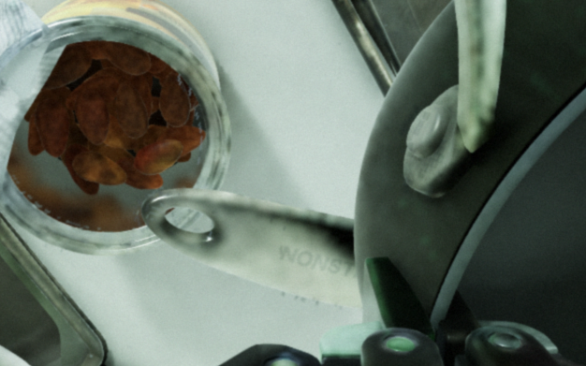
<question>Need depth of the almond at (86, 162) from the camera.
a. 5.6 in
b. 11.9 in</question>
<answer>b.</answer>
<question>For the spot at (445, 249) and the grey frying pan at (308, 256), which is farther from the camera?
a. the grey frying pan at (308, 256)
b. the spot at (445, 249)</question>
<answer>a.</answer>
<question>Which is nearer in depth, the spot at (469, 338) or the spot at (126, 251)?
a. the spot at (469, 338)
b. the spot at (126, 251)</question>
<answer>a.</answer>
